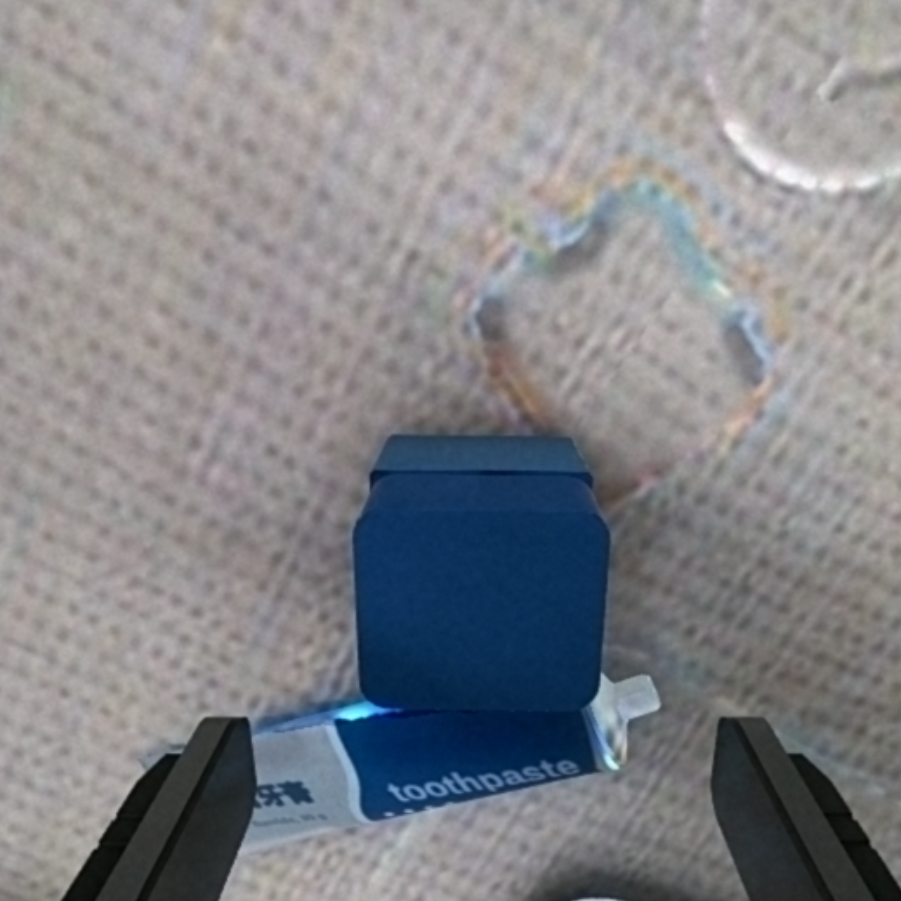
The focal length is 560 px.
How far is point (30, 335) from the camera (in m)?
0.176
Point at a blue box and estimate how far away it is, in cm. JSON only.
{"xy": [433, 582], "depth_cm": 13.6}
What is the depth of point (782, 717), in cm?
20.8
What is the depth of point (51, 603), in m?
0.197
